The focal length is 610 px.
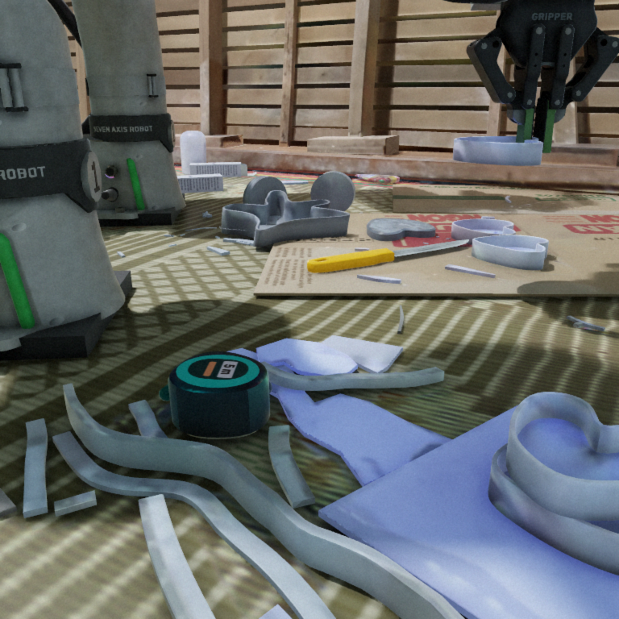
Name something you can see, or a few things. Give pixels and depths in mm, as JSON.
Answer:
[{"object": "small white product box", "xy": [190, 187], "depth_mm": 1147}, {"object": "white heart mould", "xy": [521, 154], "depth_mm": 510}, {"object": "yellow handled knife", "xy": [313, 265], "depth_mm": 632}, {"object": "foam strip", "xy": [171, 554], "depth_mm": 255}]

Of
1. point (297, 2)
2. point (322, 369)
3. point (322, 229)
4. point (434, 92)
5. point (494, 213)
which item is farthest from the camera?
point (297, 2)

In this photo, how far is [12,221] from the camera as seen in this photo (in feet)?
1.453

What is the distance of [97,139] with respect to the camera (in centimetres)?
88.0

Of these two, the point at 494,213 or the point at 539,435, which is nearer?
the point at 539,435

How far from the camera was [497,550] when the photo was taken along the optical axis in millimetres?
255

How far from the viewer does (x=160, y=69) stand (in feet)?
2.893

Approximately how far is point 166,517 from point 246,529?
0.124 ft

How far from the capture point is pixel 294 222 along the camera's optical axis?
2.511ft

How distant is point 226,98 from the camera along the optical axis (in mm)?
1551

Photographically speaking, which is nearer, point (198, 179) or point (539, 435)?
point (539, 435)

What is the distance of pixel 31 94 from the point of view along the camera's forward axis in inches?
16.97

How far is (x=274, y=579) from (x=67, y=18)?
0.928 metres

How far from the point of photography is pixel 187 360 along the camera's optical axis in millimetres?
371

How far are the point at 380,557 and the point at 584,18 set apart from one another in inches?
19.26

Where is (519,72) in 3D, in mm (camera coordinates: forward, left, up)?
(541, -187, 212)

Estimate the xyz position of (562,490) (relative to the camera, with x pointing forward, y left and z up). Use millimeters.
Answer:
(244, -102, -73)
